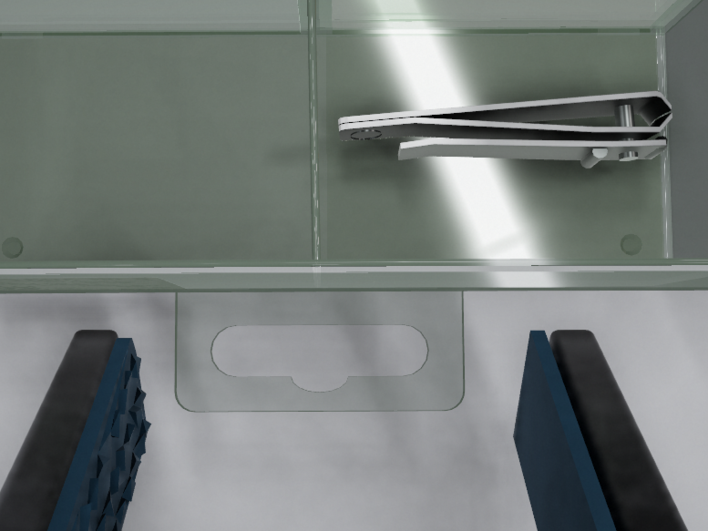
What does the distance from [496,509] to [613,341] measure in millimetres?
37

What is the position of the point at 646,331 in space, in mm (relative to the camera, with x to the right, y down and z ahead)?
(53, 12, 153)

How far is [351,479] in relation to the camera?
0.490 feet

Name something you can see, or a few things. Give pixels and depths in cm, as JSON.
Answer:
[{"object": "metal nail clipper", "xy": [467, 122], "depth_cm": 14.3}]

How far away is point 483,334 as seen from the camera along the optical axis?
0.153 meters

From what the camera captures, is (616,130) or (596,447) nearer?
(596,447)

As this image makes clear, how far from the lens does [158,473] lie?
0.148 meters

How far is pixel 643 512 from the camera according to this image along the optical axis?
0.292 feet

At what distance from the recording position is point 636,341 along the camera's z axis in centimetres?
15.3

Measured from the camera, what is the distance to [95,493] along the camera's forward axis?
0.309ft

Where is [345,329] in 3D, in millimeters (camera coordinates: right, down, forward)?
(-2, 12, 152)

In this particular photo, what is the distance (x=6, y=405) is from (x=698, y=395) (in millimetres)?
125

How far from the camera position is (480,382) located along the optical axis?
0.497 feet

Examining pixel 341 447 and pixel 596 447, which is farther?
pixel 341 447

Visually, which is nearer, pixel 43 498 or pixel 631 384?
pixel 43 498

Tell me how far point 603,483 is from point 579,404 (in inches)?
0.49

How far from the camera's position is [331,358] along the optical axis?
151 mm

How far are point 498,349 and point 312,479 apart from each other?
41 mm
